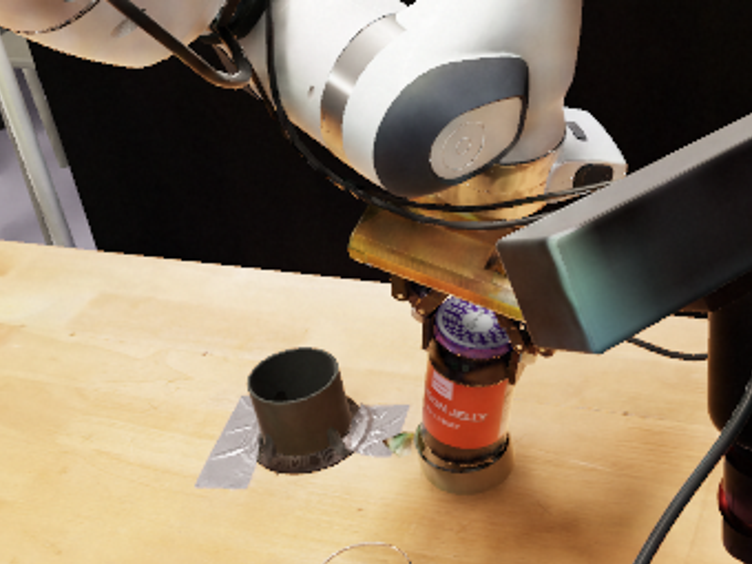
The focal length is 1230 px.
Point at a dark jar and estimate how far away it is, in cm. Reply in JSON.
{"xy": [476, 401], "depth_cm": 94.4}
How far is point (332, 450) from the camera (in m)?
1.058
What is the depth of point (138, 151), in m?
1.622
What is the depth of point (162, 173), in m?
1.643
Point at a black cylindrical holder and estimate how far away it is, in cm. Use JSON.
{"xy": [310, 436], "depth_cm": 104.4}
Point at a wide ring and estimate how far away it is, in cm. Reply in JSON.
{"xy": [483, 478], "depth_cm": 99.7}
